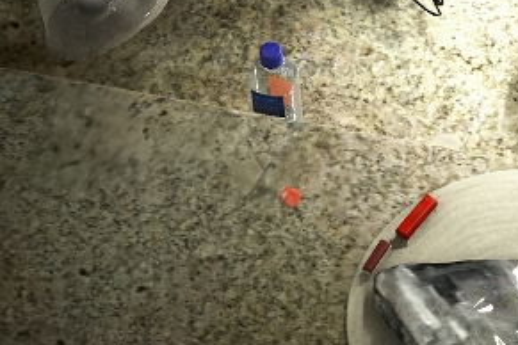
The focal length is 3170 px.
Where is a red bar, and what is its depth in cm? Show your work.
Location: (406, 233)
Edge pixels: (399, 238), (433, 197)
Apparent span = √((433 - 399)² + (238 - 197)²) = 53 px
Actual span ≈ 7.1 cm
Depth = focal length · actual span / apparent span = 3170 · 7.1 / 53 = 424.7 cm
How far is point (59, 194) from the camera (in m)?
4.128
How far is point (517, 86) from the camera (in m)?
4.388
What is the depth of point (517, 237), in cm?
408.7
